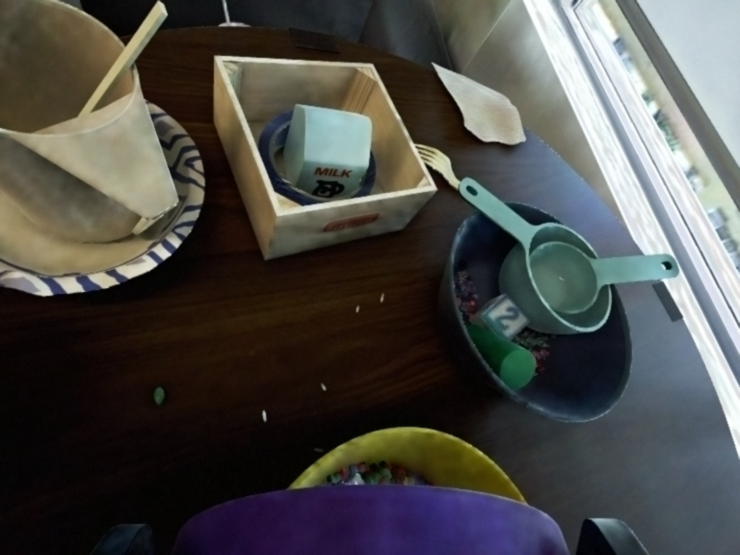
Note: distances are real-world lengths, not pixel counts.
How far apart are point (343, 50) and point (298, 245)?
26.5cm

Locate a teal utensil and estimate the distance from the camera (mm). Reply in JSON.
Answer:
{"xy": [512, 282], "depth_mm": 287}

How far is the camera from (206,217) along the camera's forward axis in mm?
268

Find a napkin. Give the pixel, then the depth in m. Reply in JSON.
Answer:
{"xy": [499, 124], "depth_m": 0.447}

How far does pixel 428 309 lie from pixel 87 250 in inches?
9.79

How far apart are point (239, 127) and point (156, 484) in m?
0.220

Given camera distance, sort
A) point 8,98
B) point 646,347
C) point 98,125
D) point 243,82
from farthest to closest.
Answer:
1. point 646,347
2. point 243,82
3. point 8,98
4. point 98,125

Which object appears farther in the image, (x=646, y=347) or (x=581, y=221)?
(x=581, y=221)

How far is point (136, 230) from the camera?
0.221 m

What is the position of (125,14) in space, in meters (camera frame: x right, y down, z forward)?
(-0.693, -0.745, 1.021)

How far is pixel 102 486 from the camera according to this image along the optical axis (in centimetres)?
19.0

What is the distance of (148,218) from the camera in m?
0.177

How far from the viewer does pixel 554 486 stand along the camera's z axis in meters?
0.292

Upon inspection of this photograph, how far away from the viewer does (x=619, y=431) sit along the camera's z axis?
34.1 cm

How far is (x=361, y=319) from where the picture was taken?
0.284 metres

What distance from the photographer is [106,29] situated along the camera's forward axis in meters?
0.174

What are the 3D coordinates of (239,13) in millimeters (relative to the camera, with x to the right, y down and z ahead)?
(-386, -780, 1065)

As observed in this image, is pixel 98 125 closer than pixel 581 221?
Yes

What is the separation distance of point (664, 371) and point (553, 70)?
36.65 inches

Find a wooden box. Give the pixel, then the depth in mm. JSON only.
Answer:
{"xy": [247, 92], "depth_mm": 282}
